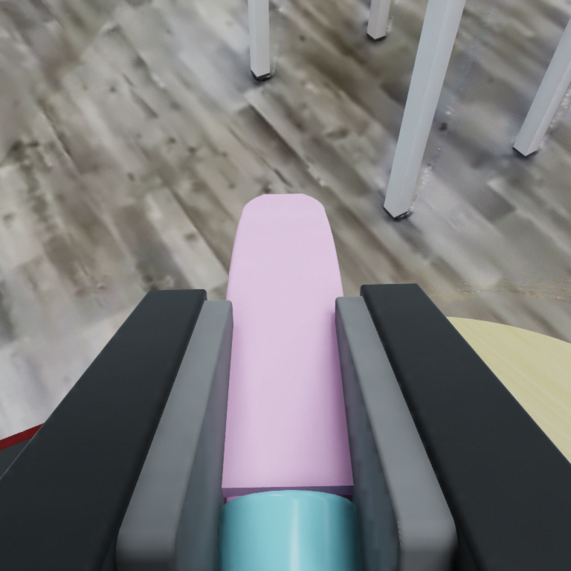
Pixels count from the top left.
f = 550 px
<question>How much larger is the depth of the white table near <437, 10> than that of the surface at <360, 414>?
a. 394.1 cm
b. 249.4 cm
c. 157.9 cm
d. 99.9 cm</question>
<answer>d</answer>
<question>Work out how far the surface at <422, 552> is from the camera's viewpoint.
a. 8.7 cm
b. 6.0 cm
c. 2.9 cm
d. 4.1 cm</question>
<answer>c</answer>
<question>Measure how far the surface at <547, 106> and the white table near <437, 10> are from each other.
a. 63.0 cm
b. 30.0 cm
c. 277.2 cm
d. 132.2 cm</question>
<answer>a</answer>
<question>Work out how far the surface at <298, 307> is from the camera's viewpoint.
a. 11.1 cm
b. 6.5 cm</question>
<answer>b</answer>
